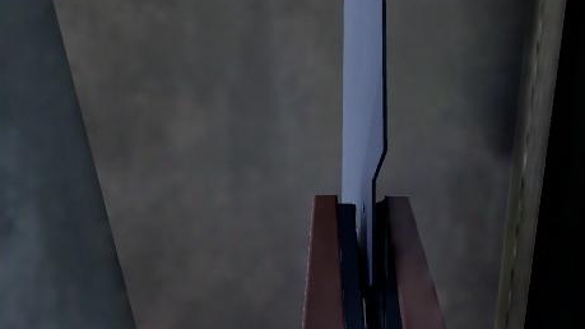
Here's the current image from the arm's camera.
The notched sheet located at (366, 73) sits 5in from the camera.
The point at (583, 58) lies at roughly 25in from the camera.
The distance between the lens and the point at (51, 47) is 24in.
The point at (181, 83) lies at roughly 27in from the camera.
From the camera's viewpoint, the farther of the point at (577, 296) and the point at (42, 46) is the point at (577, 296).
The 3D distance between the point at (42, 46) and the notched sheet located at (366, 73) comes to 20in.
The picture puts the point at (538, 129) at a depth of 28in.
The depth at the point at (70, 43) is 25in.
